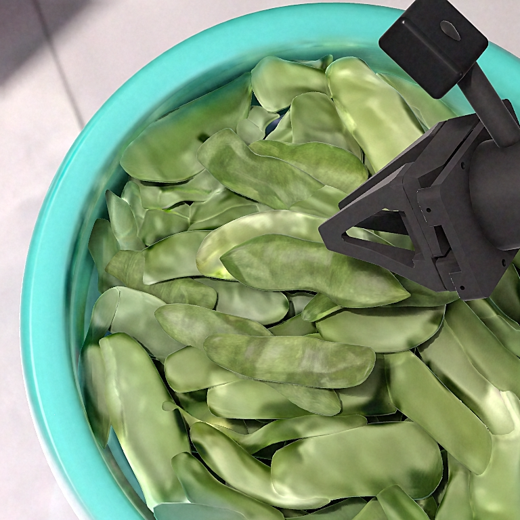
Quick check: width of the green pod seen at (267, 357)? (in cm) Return JSON.
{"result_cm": 2.7}
The green pod seen at (267, 357) — how long is it? (in cm) Return JSON.
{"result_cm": 9.8}
